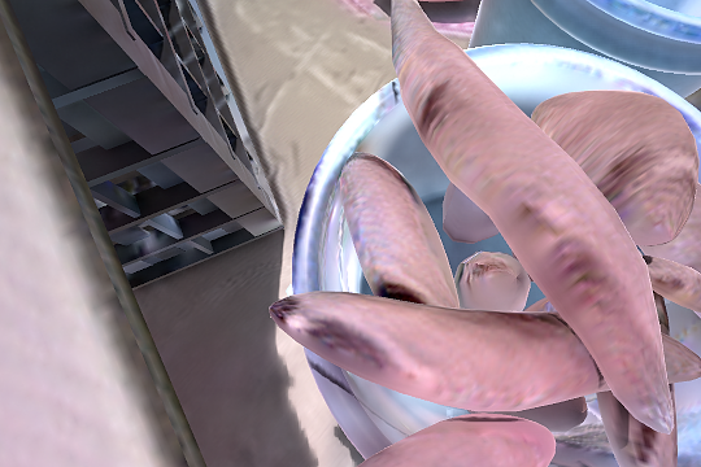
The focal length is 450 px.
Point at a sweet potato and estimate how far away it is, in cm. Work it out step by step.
Position in the image: (480, 376)
Endpoints: (294, 340), (599, 369)
Apparent size = √((599 - 294)² + (369 - 340)²) = 306 px
Physical size ≈ 9.9 cm
Depth = focal length × physical size / apparent size = 450 × 9.9 / 306 = 14.6 cm
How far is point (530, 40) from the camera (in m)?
0.289
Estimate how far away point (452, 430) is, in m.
0.155
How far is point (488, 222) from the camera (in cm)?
27.1
